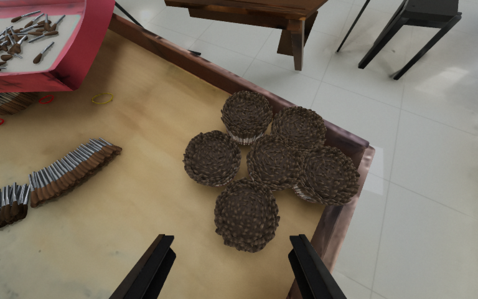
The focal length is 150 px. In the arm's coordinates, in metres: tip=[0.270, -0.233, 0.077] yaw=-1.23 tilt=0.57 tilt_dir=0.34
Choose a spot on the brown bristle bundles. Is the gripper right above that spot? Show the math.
Brown bristle bundles: pixel (307, 128)
Spot straight below the gripper: (233, 226)
Error right in the picture: about 0.098 m
Error up in the picture: about 0.118 m
Picture right, in the arm's axes = (cos(yaw), sin(yaw)) = (cos(-1.23), sin(-1.23)) = (0.334, -0.942)
Picture up, in the arm's axes = (-sin(yaw), cos(yaw)) = (0.942, 0.334)
Move = error right * picture right + error up * picture up = 0.098 * (0.334, -0.942) + 0.118 * (0.942, 0.334) = (0.144, -0.053) m
Goal = tip + move = (0.270, -0.233) + (0.144, -0.053) = (0.414, -0.286) m
Length of the move = sqrt(0.144^2 + (-0.053)^2) = 0.153 m
Lined up (within 0.02 m)? 0.153 >= 0.02, so no
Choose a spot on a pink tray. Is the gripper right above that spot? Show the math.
Pink tray: pixel (71, 68)
Spot straight below the gripper: (233, 226)
Error right in the picture: about -0.231 m
Error up in the picture: about 0.204 m
Picture right, in the arm's axes = (cos(yaw), sin(yaw)) = (cos(-1.23), sin(-1.23)) = (0.334, -0.942)
Picture up, in the arm's axes = (-sin(yaw), cos(yaw)) = (0.942, 0.334)
Move = error right * picture right + error up * picture up = -0.231 * (0.334, -0.942) + 0.204 * (0.942, 0.334) = (0.115, 0.286) m
Goal = tip + move = (0.270, -0.233) + (0.115, 0.286) = (0.385, 0.053) m
Length of the move = sqrt(0.115^2 + 0.286^2) = 0.308 m
Lined up (within 0.02 m)? 0.308 >= 0.02, so no
